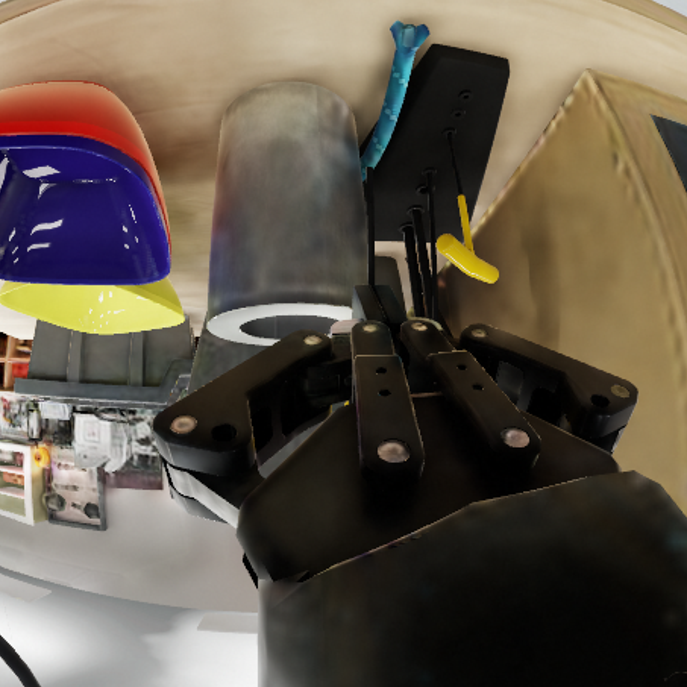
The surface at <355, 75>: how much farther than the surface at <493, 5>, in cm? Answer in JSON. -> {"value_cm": 5.8}
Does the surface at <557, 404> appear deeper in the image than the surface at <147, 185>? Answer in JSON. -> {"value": false}
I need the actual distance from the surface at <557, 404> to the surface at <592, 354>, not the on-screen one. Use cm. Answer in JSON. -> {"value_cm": 18.1}
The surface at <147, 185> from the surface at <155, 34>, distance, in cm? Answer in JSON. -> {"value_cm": 9.7}
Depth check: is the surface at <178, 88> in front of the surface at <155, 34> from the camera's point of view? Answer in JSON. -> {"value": false}
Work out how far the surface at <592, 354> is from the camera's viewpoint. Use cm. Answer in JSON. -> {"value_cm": 25.7}
